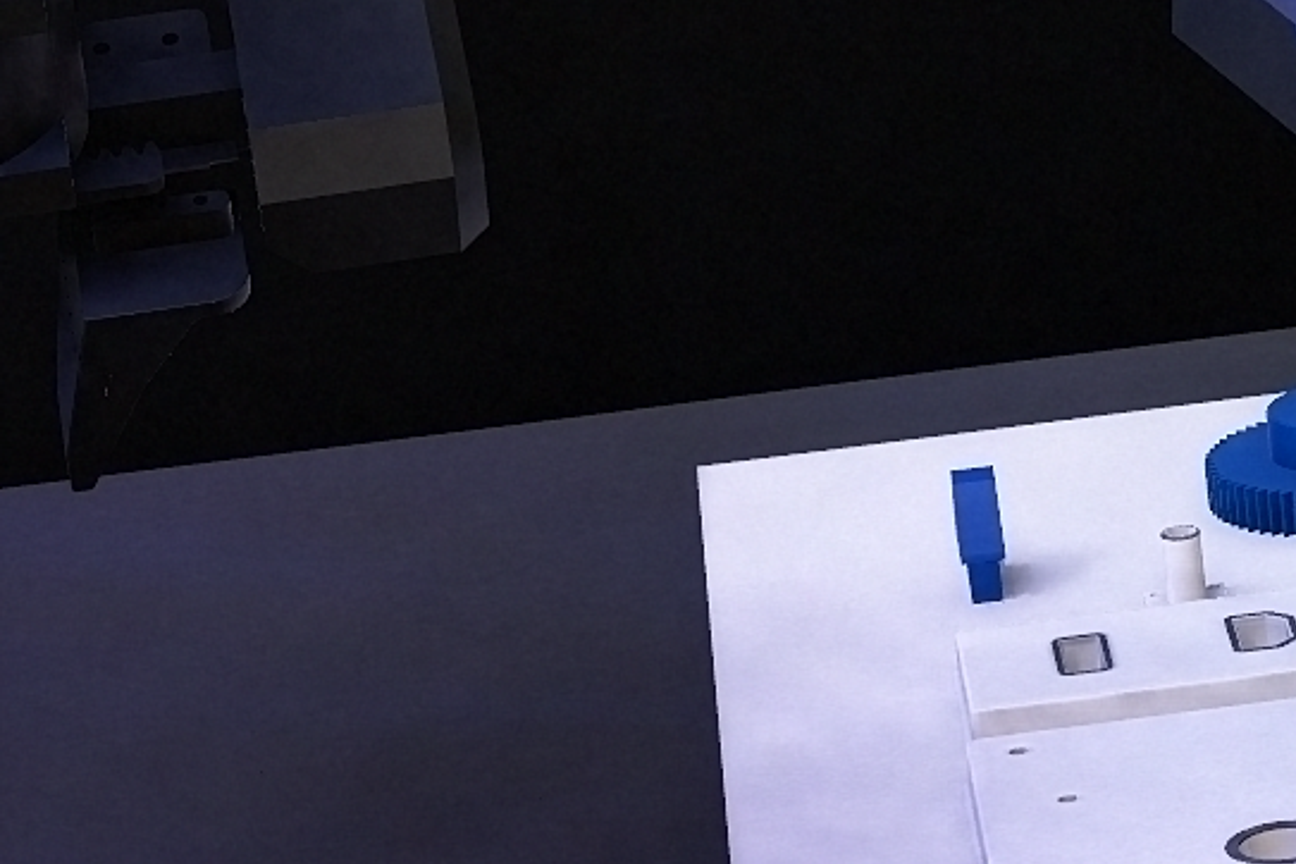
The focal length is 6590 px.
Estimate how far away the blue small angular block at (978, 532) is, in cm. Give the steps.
Real size ~ 2.9 cm
Edge pixels: (969, 468), (988, 601)
Apparent size = sqrt((988 - 969)**2 + (601 - 468)**2) = 134 px
Distance from the camera = focal length * real size / apparent size = 6590 * 2.9 / 134 = 142.6 cm
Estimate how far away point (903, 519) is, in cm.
146.5
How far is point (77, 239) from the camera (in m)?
1.146
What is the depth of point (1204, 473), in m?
1.474
